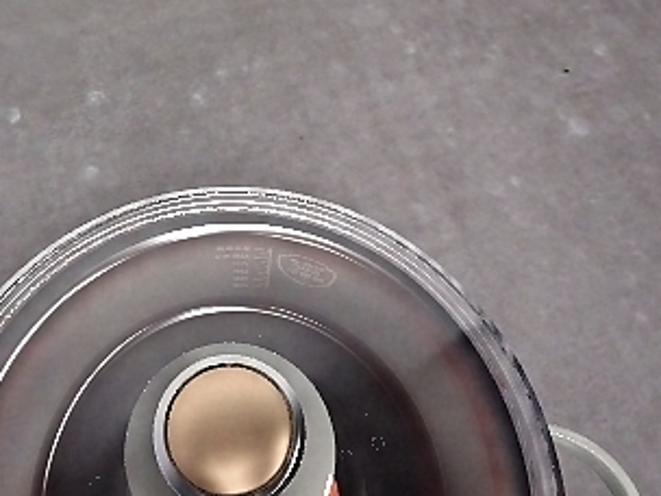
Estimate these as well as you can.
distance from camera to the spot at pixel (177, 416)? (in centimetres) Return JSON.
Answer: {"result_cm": 18.8}
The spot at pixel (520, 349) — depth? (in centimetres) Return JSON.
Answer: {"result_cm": 42.2}
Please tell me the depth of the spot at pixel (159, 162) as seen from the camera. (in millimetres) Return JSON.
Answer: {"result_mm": 449}
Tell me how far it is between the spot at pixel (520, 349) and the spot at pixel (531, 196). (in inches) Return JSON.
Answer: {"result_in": 4.5}
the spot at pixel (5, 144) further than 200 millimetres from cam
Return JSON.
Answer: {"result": true}
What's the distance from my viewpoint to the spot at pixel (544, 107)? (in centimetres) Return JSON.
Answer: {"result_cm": 51.4}
